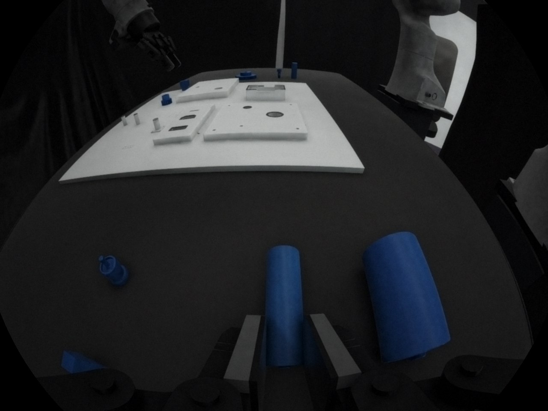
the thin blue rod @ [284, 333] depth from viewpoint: 60 mm
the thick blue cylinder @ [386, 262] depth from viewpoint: 80 mm
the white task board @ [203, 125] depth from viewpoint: 236 mm
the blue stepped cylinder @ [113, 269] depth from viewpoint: 86 mm
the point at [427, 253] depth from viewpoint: 112 mm
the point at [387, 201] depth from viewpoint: 149 mm
